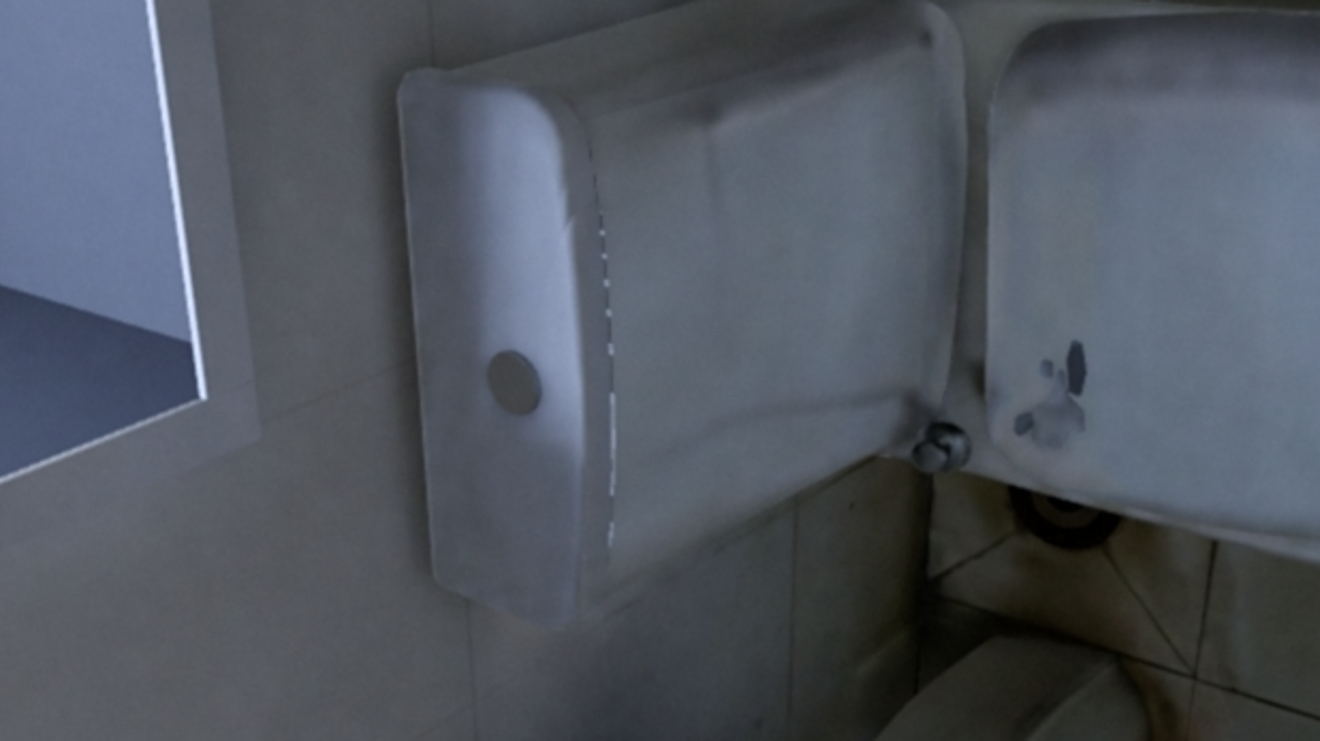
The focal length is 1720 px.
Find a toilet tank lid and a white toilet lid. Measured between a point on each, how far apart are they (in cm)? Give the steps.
Toilet tank lid: at (517, 325), depth ≈ 107.9 cm
White toilet lid: at (1190, 259), depth ≈ 109.8 cm
Offset in the image plane ≈ 43.2 cm
Depth offset = 109.8 − 107.9 = 1.9 cm
Distance = √(offset in the image plane² + depth offset²) = √(43.2² + 1.9²) = 43.2 cm
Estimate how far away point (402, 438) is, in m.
1.22
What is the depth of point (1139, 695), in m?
1.73
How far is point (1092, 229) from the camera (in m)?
1.14
